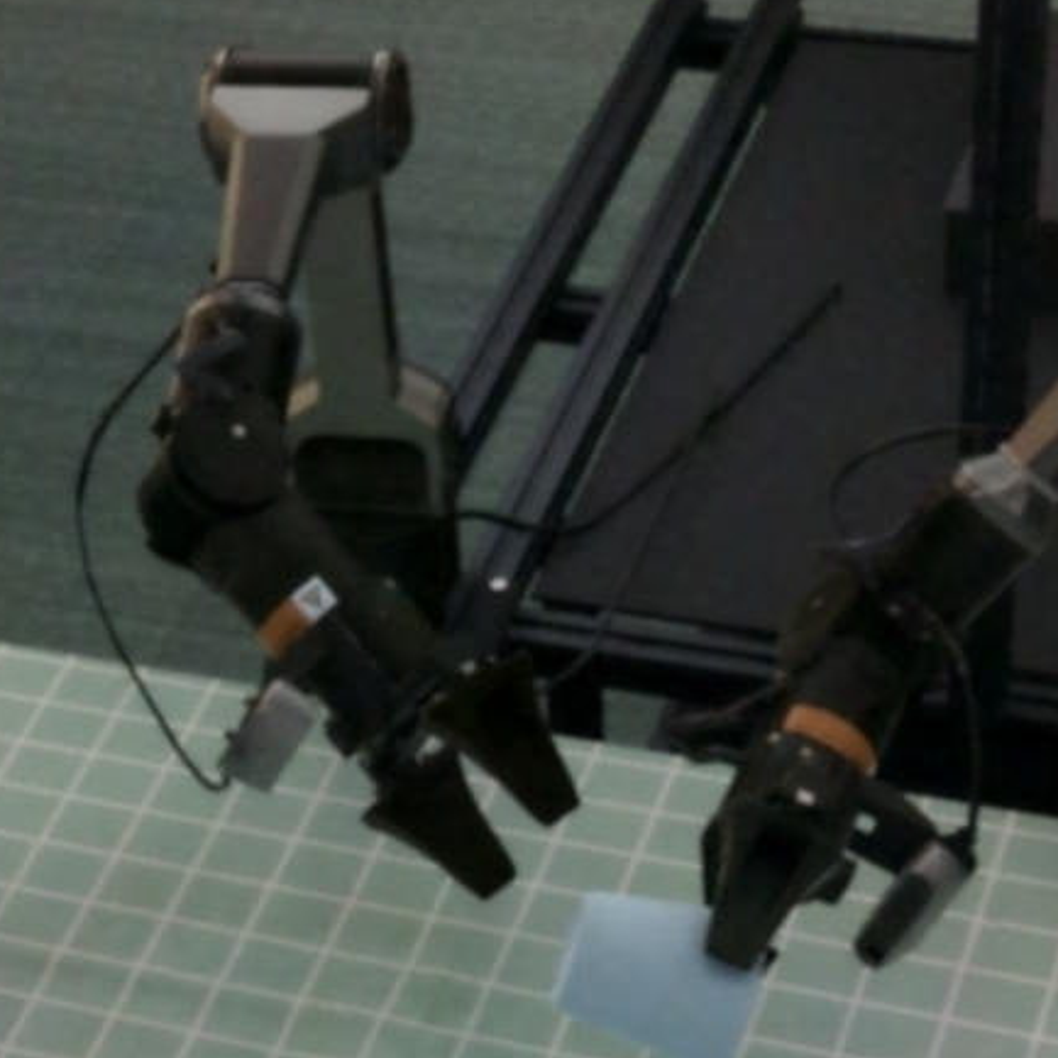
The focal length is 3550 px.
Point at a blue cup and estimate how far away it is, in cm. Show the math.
Position in the image: (648, 985)
Edge pixels: (564, 934), (752, 1009)
Size in pixels = √((752 - 564)² + (1009 - 934)²) = 202 px
Physical size ≈ 9.6 cm
Depth = focal length · physical size / size in pixels = 3550 · 9.6 / 202 = 168.7 cm
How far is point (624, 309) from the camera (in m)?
2.35
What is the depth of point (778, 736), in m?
1.65
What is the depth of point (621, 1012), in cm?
157.6
